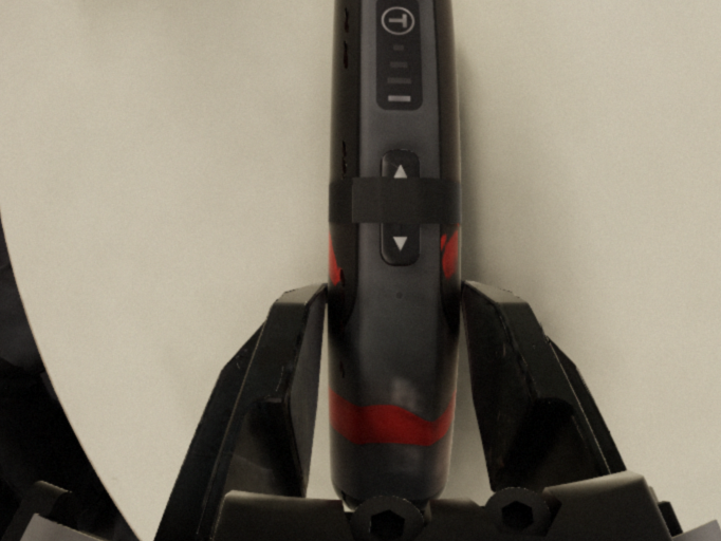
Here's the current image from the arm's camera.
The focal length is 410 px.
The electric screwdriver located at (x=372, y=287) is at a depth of 3.5 inches.
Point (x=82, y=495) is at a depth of 10.0 inches.
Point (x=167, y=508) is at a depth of 1.7 inches.
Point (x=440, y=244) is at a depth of 3.4 inches.
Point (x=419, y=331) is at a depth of 3.5 inches.
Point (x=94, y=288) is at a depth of 5.5 inches.
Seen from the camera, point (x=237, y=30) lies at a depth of 5.0 inches.
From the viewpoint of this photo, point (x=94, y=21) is 4.9 inches away.
